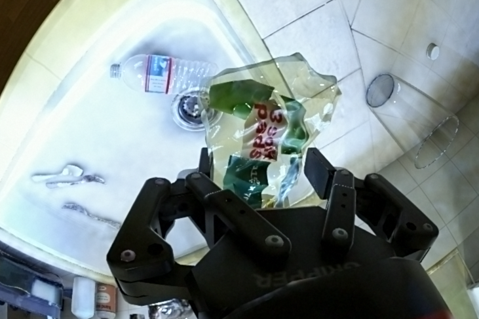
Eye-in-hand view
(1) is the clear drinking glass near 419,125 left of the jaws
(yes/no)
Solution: no
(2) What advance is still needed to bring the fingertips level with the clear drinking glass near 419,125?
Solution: 3.2 cm along the approach axis.
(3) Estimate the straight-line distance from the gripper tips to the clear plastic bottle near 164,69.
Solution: Close to 25.3 cm.
